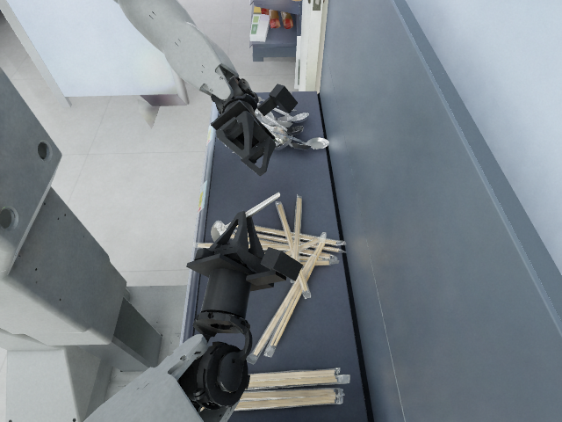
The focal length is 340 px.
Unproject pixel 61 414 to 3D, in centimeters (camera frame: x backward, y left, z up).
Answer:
(-98.3, 62.9, -58.1)

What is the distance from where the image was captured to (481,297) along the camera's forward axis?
25.5cm

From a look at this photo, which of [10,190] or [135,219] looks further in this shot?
[135,219]

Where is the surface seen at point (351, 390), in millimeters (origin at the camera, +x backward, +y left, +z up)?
(-584, -120, -305)

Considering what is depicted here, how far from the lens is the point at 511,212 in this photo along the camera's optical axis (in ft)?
0.762

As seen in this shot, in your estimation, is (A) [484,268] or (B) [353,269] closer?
(A) [484,268]

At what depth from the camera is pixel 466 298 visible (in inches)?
10.82

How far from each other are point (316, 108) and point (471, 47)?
2.064 feet

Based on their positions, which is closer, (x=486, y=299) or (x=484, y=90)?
(x=486, y=299)

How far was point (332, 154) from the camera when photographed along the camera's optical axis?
88.0cm

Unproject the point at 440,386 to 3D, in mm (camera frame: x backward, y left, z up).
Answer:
(-325, -151, -166)

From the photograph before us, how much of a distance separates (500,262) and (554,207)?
11.8cm

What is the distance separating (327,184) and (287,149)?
0.156 metres

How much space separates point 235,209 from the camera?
80.6 cm

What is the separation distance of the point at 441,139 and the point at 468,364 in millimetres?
190

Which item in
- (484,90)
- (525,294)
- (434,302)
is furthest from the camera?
(484,90)

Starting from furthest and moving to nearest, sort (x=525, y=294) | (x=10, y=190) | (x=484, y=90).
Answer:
(x=10, y=190) → (x=484, y=90) → (x=525, y=294)

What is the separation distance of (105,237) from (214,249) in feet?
5.004

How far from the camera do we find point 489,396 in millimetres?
249

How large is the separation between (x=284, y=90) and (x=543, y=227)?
15.95 inches

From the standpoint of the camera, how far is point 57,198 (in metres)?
0.626

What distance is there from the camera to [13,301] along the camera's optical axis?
571 millimetres

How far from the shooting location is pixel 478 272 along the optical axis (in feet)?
0.847
